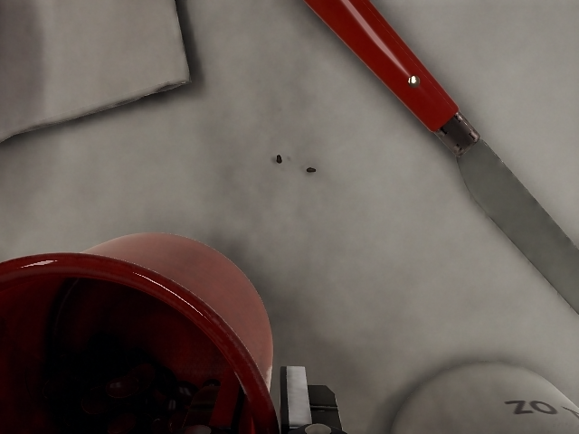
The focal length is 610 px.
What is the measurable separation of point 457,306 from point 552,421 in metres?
0.064

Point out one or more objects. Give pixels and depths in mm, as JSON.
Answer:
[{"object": "red handled knife", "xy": [378, 56], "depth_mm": 227}]

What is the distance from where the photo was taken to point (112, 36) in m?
0.232

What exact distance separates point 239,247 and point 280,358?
4.9 centimetres

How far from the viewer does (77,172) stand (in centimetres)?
24.4

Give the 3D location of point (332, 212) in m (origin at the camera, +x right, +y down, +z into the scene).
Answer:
(0.017, -0.002, 0.244)

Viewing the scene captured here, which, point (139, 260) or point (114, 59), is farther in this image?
point (114, 59)

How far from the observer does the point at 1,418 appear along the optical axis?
17.8 centimetres

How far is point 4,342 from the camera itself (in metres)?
0.179

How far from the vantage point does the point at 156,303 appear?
210mm

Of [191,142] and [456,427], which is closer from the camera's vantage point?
[456,427]

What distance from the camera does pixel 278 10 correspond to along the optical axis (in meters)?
0.237

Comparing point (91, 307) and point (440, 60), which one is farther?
point (440, 60)

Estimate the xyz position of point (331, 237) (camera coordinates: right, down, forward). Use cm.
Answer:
(1.7, 0.8, 24.5)

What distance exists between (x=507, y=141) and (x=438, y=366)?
0.095 metres

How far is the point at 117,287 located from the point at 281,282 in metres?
0.068

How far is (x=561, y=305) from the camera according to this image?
0.247 m

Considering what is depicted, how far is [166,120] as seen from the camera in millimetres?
242
